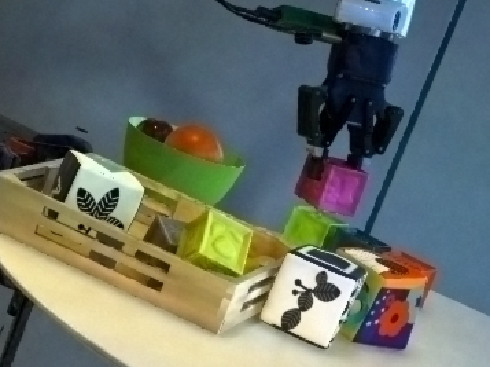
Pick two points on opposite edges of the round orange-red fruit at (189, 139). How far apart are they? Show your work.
Physical size ≈ 6.3 cm
Edges: (171, 133), (222, 150)
Apparent size = √((222 − 171)² + (150 − 133)²) = 54 px
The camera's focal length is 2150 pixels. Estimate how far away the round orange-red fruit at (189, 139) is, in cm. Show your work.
Depth = focal length × physical size / apparent size = 2150 × 6.3 / 54 = 250.8 cm
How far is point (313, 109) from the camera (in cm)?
241.9
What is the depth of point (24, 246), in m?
2.19
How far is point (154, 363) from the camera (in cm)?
195.9
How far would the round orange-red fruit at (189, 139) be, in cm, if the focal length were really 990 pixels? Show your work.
Depth = focal length × physical size / apparent size = 990 × 6.3 / 54 = 115.5 cm
